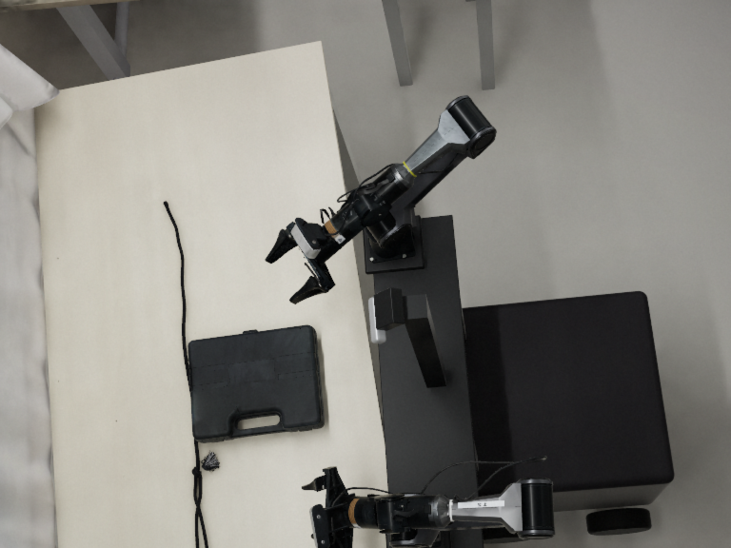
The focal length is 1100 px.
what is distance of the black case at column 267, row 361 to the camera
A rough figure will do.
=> 2.3m
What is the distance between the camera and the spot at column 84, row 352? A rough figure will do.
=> 2.4m
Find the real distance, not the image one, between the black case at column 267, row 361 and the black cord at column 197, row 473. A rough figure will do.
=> 0.3m
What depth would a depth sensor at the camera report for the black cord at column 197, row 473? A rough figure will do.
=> 2.3m
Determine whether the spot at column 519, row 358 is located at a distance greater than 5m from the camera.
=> no
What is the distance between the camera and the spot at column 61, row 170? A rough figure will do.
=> 2.6m
